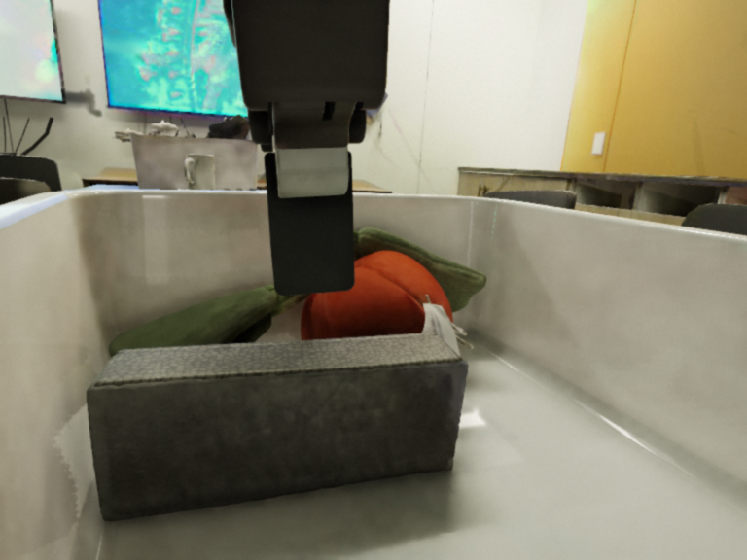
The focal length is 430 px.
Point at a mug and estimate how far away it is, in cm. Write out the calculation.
Location: (205, 172)
Edges: (184, 172), (214, 172)
Span in pixels = 214 - 184 = 30 px
Real span ~ 8.8 cm
Depth = focal length * real span / span in pixels = 430 * 8.8 / 30 = 126.1 cm
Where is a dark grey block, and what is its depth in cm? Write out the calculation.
Location: (165, 447)
Edges: (90, 439), (464, 387)
Span in pixels = sqrt((464 - 90)**2 + (439 - 387)**2) = 378 px
Real span ~ 12.4 cm
Depth = focal length * real span / span in pixels = 430 * 12.4 / 378 = 14.1 cm
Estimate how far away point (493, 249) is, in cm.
29.7
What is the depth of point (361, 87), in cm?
8.1
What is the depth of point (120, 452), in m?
0.135
